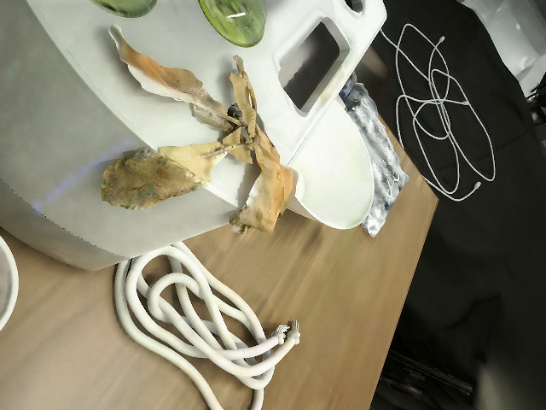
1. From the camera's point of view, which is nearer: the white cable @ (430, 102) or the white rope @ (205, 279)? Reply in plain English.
Of the two, the white cable @ (430, 102) and the white rope @ (205, 279), the one nearest the camera is the white rope.
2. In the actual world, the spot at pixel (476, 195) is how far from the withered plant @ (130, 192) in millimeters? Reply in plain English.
From the spot at pixel (476, 195) to the withered plant @ (130, 192) it is 1190 mm.
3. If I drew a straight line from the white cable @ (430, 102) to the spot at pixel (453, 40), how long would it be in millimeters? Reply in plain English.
A straight line from the white cable @ (430, 102) to the spot at pixel (453, 40) would be 368 mm long.
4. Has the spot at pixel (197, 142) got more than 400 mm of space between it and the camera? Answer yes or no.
No
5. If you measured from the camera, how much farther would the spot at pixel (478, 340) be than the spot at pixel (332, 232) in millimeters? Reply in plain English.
Seen from the camera, the spot at pixel (478, 340) lies further off than the spot at pixel (332, 232) by about 551 mm.
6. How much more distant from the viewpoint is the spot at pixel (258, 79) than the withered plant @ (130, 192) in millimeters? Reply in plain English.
Subtracting the depth of the withered plant @ (130, 192) from that of the spot at pixel (258, 79) gives 42 mm.
